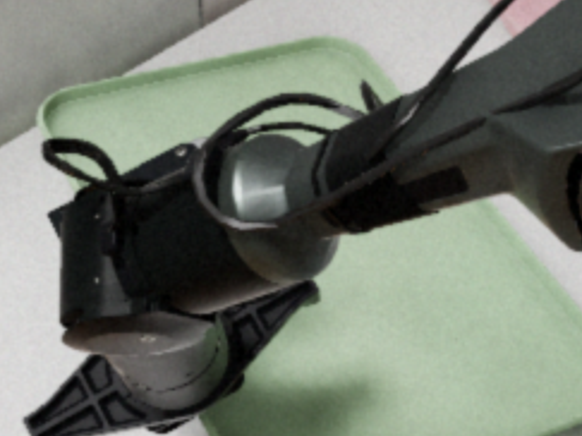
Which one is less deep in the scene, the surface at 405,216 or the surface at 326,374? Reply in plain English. Looks like the surface at 405,216.
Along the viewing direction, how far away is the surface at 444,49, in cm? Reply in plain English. About 104.0 centimetres.
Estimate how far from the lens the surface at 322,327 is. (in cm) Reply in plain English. Roughly 83.6 centimetres.
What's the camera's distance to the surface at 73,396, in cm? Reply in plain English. The depth is 69.5 centimetres.
